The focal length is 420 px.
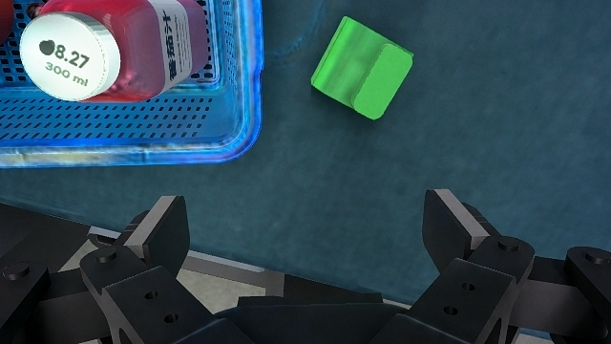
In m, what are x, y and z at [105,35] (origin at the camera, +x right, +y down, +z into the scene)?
(-0.095, -0.065, 0.199)

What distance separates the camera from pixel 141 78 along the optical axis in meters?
0.225

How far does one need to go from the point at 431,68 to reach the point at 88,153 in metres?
0.294

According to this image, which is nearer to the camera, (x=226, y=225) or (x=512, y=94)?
(x=512, y=94)

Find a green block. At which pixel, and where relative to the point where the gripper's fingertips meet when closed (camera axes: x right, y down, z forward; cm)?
(374, 72), offset (5.4, -9.2, 16.9)

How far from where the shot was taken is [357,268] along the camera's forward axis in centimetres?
45.7

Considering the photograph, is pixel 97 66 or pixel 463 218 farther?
pixel 97 66

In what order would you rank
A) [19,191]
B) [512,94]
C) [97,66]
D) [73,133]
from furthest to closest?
[19,191], [512,94], [73,133], [97,66]

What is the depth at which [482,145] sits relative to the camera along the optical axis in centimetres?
40.7

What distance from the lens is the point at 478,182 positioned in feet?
1.382

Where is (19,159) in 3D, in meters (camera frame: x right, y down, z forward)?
(-0.208, -0.009, 0.303)

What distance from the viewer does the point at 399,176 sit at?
0.418 metres

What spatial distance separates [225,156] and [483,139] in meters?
0.253

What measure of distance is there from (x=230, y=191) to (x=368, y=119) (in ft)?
0.506

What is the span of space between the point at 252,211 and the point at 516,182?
269 millimetres

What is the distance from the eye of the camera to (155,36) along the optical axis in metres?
0.233

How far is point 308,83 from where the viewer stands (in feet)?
1.261

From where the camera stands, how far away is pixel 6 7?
342mm
